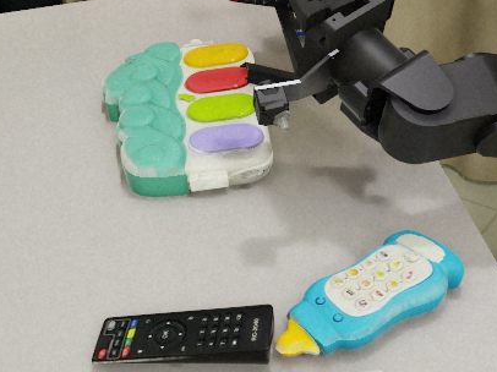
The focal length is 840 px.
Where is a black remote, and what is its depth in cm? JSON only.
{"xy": [121, 335], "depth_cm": 67.4}
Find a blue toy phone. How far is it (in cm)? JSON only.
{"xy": [345, 313], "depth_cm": 64.4}
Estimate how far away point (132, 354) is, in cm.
65.6
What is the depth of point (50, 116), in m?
0.991
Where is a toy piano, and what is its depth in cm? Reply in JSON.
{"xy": [160, 130], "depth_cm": 87.7}
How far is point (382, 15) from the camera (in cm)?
69.8
